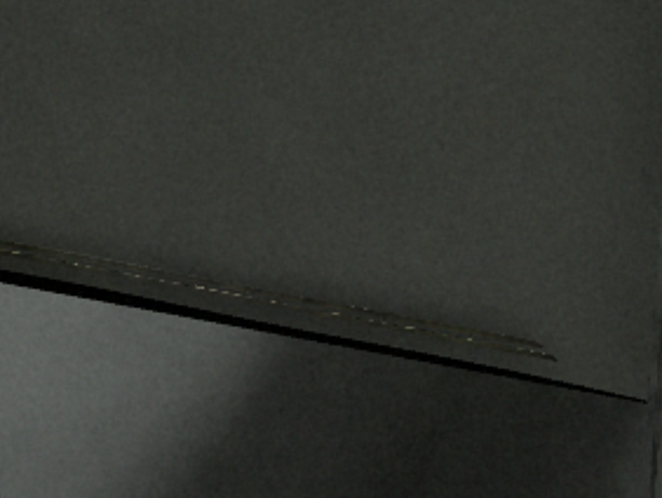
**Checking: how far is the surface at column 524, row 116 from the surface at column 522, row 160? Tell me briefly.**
Best guess: 0.07 metres.

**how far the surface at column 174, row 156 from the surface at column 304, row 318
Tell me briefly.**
About 0.32 metres, straight-line.

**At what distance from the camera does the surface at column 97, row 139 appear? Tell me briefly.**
Estimated at 2.06 metres.

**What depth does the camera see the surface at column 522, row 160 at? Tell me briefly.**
Close to 1.76 metres.

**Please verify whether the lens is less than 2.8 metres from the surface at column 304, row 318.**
yes

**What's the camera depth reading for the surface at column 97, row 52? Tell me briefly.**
It's roughly 1.97 metres from the lens.

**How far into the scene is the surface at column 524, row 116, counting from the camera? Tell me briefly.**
It's about 1.72 metres away.

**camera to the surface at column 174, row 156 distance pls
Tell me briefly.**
Close to 2.01 metres.

